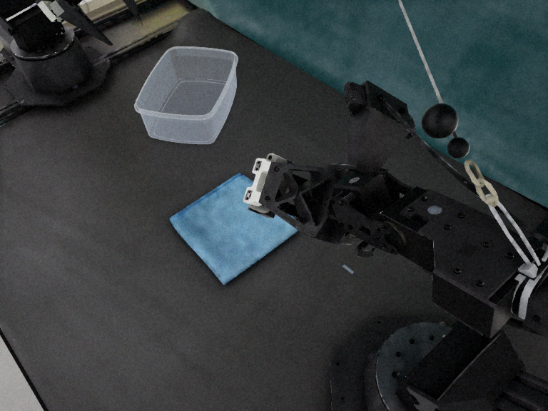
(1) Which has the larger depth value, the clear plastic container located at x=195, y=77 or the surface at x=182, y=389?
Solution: clear plastic container located at x=195, y=77
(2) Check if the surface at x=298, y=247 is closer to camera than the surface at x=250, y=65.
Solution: yes
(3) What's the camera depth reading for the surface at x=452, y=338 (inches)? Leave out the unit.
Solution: 17
